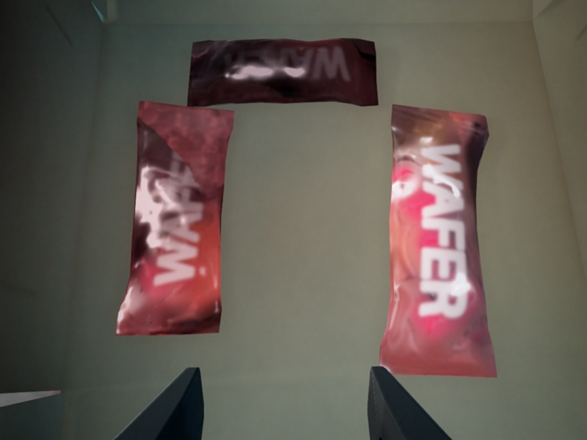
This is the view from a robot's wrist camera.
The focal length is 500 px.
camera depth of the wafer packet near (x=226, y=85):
20 cm
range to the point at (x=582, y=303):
18 cm
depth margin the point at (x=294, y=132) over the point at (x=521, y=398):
3 cm
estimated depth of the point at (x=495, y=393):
18 cm
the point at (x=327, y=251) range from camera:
19 cm
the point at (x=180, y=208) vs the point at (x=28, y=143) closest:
The point at (x=28, y=143)
